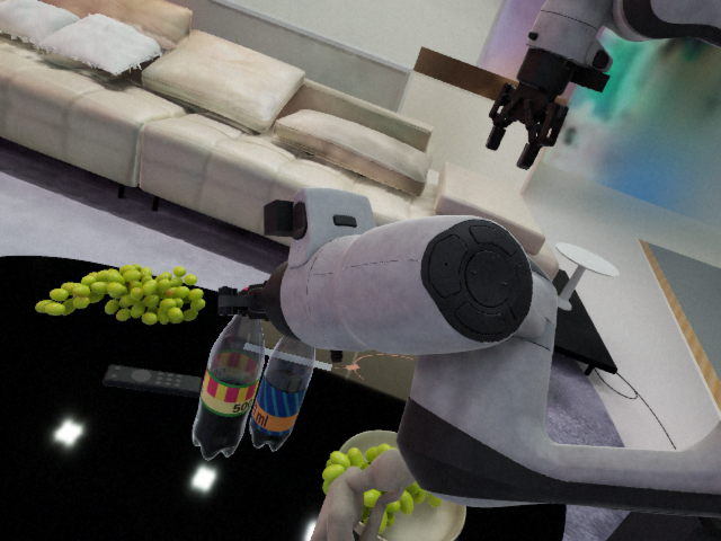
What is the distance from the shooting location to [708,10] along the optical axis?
58.5cm

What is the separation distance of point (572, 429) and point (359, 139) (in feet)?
4.825

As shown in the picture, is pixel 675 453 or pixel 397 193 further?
pixel 397 193

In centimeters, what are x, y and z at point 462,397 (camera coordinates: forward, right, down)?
(32.5, 6.6, 8.2)

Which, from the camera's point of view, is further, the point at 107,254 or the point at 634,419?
the point at 634,419

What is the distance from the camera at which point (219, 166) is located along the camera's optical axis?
6.336 ft

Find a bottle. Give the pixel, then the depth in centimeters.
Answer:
(219, 424), 59.4 centimeters

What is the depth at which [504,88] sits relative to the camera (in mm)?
815

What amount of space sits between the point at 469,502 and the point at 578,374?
6.356 feet

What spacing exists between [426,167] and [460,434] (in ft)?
7.084

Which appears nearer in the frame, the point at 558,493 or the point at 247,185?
the point at 558,493

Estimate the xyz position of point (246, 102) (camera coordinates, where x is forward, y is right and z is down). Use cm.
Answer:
(226.9, -51.8, -76.3)

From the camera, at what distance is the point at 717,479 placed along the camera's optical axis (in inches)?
11.14

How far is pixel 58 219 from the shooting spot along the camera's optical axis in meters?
1.804

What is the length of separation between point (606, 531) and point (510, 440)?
1.306 m

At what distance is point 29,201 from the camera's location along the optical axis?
184.9 centimetres

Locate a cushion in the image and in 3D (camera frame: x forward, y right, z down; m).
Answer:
(222,86), at (2.281, -0.628, -0.839)

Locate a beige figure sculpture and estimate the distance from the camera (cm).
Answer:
(346,508), 46.9 cm

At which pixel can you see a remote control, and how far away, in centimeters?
(112, 378), 73.5 centimeters

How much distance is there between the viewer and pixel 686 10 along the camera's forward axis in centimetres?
58.4

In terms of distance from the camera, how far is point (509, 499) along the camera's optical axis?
317 millimetres
